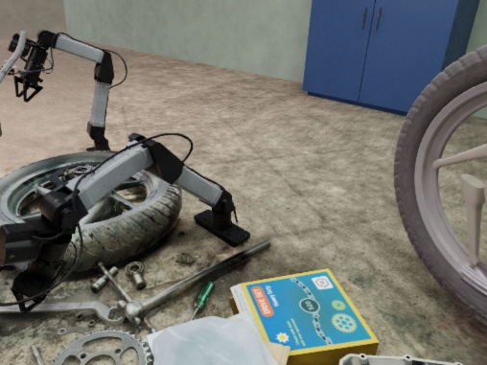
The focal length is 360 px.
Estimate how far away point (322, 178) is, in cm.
153.8
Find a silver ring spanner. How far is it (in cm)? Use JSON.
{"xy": [73, 306], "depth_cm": 80.7}
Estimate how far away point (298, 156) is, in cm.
175.9
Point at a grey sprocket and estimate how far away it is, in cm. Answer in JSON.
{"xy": [126, 337], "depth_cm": 76.7}
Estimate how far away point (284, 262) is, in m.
1.020
